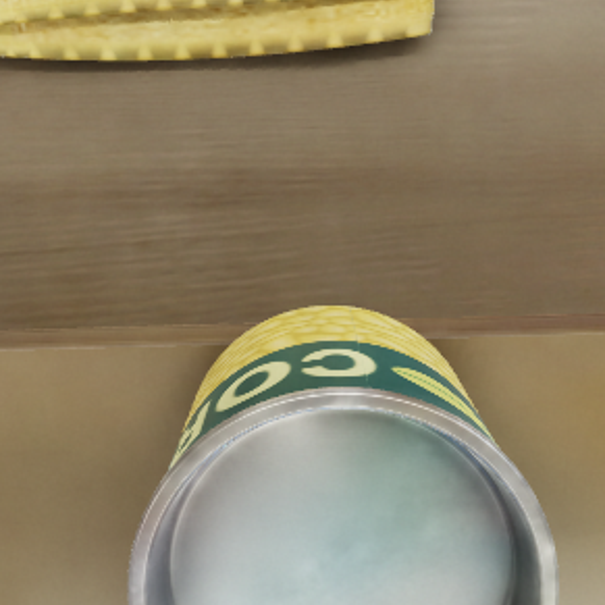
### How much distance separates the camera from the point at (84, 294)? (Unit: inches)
11.9

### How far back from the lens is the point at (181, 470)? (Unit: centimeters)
11.7

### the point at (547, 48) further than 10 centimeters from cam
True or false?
true

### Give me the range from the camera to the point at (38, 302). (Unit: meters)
0.302

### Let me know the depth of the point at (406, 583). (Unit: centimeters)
13.1

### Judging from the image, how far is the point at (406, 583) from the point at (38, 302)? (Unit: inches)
8.5

